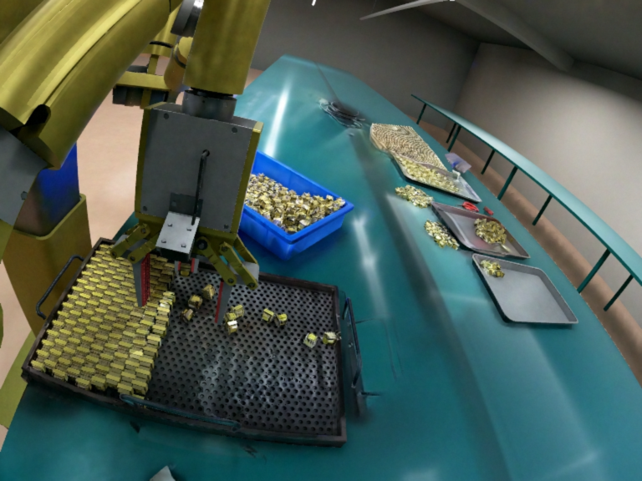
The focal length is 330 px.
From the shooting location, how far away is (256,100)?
1.578 meters

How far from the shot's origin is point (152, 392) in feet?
1.031

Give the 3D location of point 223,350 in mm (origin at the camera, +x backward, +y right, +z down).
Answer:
(-399, -128, 145)

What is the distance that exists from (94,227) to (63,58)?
1.800 meters

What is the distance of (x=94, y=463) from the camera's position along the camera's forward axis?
22.3 centimetres

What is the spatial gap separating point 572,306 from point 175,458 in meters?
1.126

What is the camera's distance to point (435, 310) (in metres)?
0.614

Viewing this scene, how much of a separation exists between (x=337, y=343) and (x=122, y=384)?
293 millimetres

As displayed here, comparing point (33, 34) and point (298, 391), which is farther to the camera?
point (298, 391)

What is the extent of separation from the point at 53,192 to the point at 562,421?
0.964 metres

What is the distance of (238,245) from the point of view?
30.3 centimetres

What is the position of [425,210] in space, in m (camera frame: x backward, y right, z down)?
(-1.029, 0.345, -0.100)

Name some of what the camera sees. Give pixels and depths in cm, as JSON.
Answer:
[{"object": "grey metal tray", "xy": [517, 295], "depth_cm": 76.6}, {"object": "blue plastic bin", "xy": [271, 235], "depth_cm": 58.6}]

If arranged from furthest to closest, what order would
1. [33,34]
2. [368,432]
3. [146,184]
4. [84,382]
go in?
1. [368,432]
2. [84,382]
3. [146,184]
4. [33,34]

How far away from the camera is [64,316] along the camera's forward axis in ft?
1.070

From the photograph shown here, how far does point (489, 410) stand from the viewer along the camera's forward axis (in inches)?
17.16

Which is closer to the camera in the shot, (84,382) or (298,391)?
(84,382)

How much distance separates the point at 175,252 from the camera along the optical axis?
0.229m
